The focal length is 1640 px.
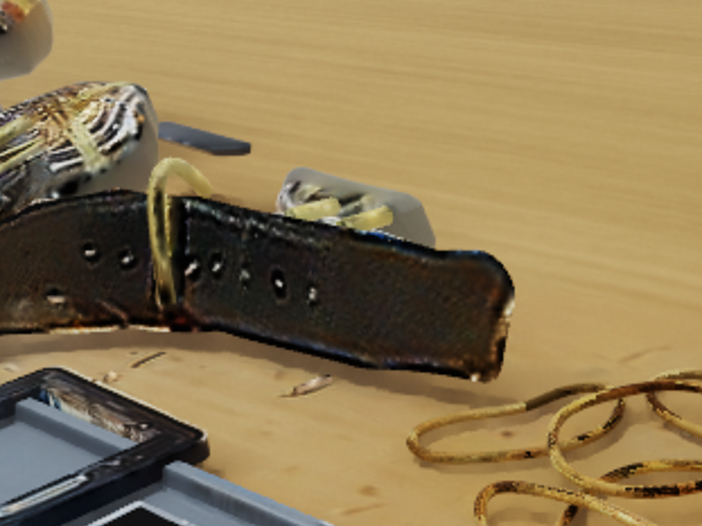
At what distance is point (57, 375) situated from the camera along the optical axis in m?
0.247

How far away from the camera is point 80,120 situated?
1.017ft

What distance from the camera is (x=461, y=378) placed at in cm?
23.7

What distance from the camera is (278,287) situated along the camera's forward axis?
0.254m

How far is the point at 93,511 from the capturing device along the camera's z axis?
212mm

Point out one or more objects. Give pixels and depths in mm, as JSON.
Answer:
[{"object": "watch strap", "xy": [303, 294], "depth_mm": 251}]

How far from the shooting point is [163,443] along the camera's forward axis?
221 mm

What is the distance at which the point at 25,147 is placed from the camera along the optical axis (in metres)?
0.309

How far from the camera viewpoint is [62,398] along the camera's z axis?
0.239 metres
